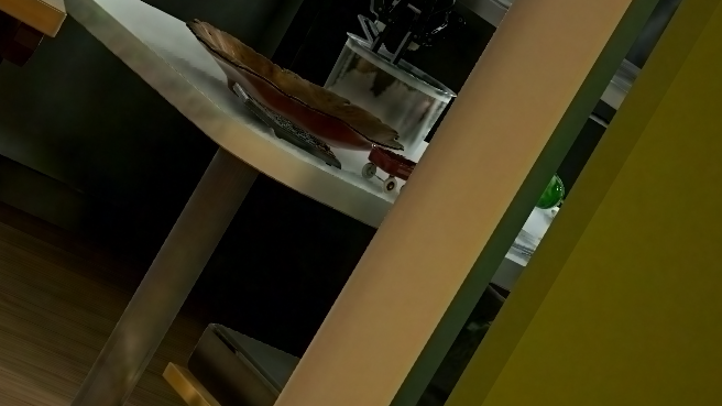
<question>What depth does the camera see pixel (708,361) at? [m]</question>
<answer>2.85</answer>
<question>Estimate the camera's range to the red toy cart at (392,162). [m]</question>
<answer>3.57</answer>
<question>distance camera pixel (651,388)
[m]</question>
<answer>2.83</answer>
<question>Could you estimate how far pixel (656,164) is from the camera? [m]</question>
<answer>2.74</answer>
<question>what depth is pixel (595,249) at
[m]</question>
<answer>2.75</answer>
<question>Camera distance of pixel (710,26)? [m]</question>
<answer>2.71</answer>
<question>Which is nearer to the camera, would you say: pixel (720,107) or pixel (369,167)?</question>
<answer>pixel (720,107)</answer>
